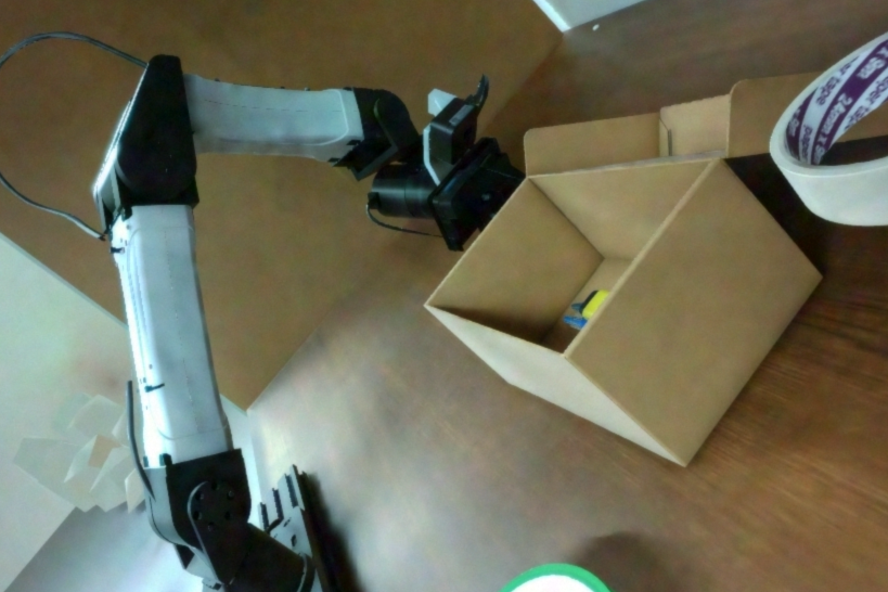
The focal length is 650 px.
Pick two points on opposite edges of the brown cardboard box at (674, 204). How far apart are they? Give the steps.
Actual size ≈ 21.2 cm
Opposite edges: (556, 404), (749, 79)
Size in the image = √((749 - 556)² + (404 - 79)²) = 378 px
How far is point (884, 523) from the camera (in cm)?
26.3
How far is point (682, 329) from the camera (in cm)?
33.9
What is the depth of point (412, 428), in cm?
60.5
